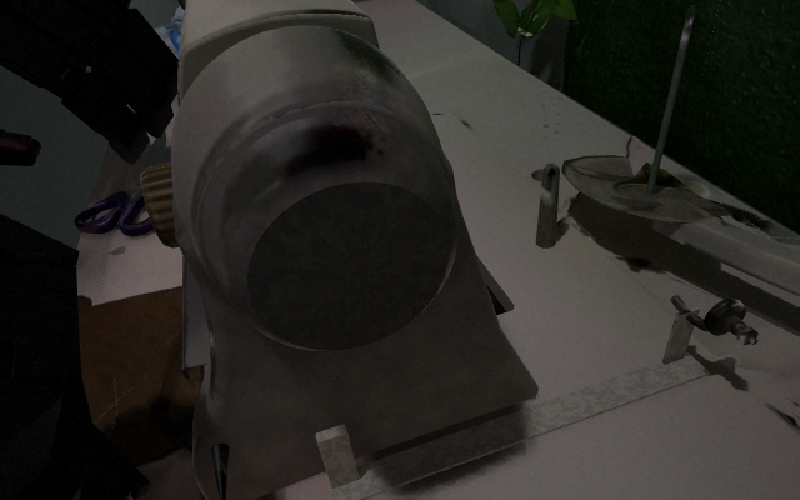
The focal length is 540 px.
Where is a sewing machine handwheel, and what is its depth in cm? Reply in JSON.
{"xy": [374, 213], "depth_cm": 15.3}
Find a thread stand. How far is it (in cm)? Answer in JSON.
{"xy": [668, 196], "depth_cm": 39.9}
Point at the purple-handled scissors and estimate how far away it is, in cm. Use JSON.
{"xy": [123, 209], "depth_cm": 51.7}
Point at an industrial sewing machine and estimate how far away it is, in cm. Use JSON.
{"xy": [229, 58], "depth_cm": 19.3}
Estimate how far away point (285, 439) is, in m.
0.262
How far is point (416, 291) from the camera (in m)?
0.175
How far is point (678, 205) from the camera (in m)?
0.359
